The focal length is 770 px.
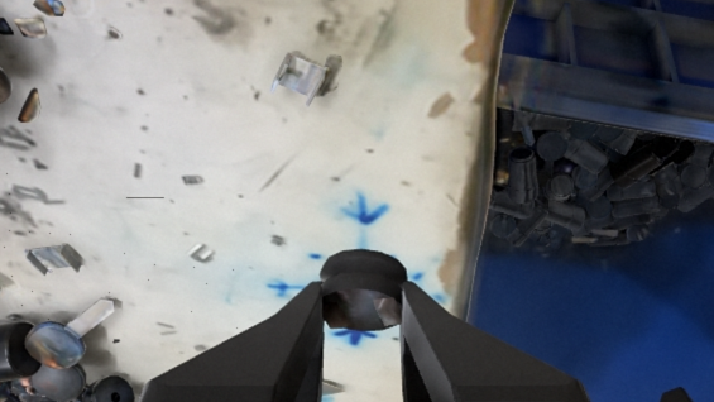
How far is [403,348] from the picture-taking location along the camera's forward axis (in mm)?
172

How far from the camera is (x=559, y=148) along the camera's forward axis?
0.592 m

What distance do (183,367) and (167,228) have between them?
0.152m

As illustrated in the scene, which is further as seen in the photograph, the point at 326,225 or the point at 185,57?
the point at 326,225

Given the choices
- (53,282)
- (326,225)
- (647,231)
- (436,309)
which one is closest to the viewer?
(436,309)

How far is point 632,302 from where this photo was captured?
78.3 cm

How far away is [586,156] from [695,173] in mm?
118

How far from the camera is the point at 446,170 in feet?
0.749

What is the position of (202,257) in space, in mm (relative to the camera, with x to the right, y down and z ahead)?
(-54, 20, 273)

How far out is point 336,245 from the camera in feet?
0.857

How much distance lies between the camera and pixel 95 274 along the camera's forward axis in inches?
11.30

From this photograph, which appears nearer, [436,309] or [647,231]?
[436,309]

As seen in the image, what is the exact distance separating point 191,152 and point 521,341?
568 mm

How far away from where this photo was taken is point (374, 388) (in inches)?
13.26

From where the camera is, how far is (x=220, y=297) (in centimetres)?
29.2

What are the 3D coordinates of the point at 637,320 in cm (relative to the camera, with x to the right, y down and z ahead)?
(28.2, 12.0, 77.3)

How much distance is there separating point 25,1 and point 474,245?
0.496ft
